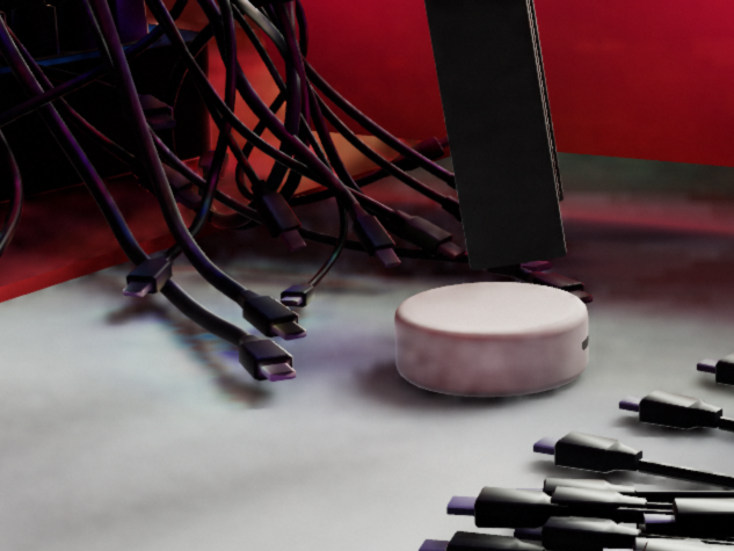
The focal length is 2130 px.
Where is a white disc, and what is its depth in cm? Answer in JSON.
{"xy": [443, 352], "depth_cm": 52.4}
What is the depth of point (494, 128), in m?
0.495
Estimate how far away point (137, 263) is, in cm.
63.3
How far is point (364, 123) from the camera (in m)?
0.681
